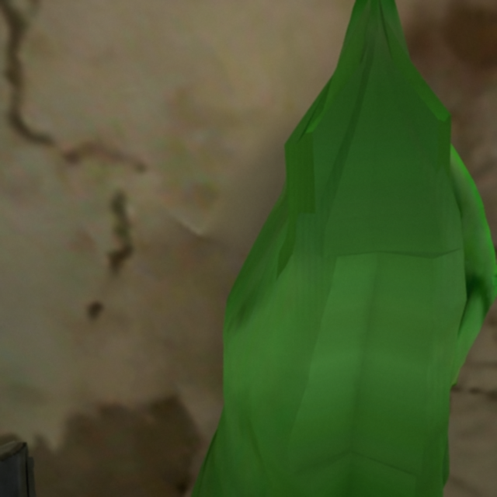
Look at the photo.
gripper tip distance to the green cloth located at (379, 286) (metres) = 0.038
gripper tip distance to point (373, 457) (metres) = 0.023
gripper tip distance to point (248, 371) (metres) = 0.022
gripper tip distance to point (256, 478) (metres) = 0.019
